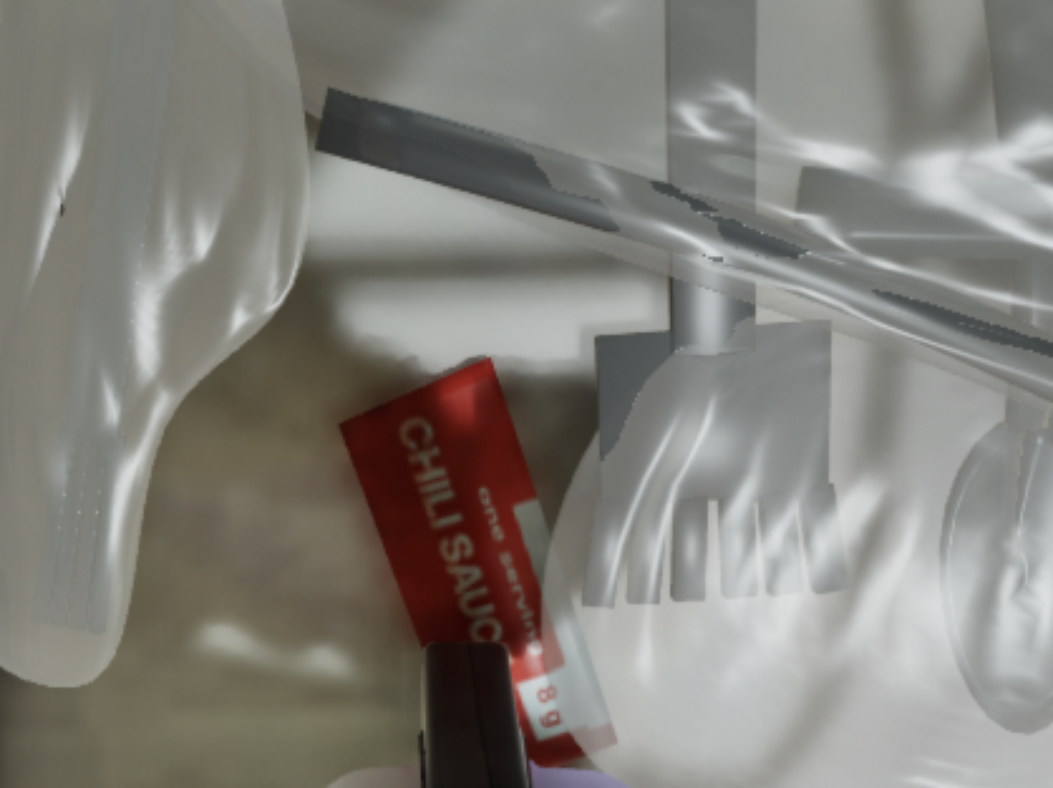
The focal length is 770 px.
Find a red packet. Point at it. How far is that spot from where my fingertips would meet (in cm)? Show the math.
Where the fingertips would meet: at (463, 702), depth: about 11.6 cm
Red packet: at (442, 469), depth: about 11.8 cm
Ahead = object depth - fingertip depth = 11.8 - 11.6 = 0.2 cm
Right of the fingertips: about -0.3 cm
Down from the fingertips: about -3.5 cm
Distance = sqrt(ahead^2 + right^2 + down^2) = sqrt(0.2^2 + (-0.3)^2 + (-3.5)^2) = 3.5 cm
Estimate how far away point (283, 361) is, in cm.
11.8
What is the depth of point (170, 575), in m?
0.124
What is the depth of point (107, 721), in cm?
12.9
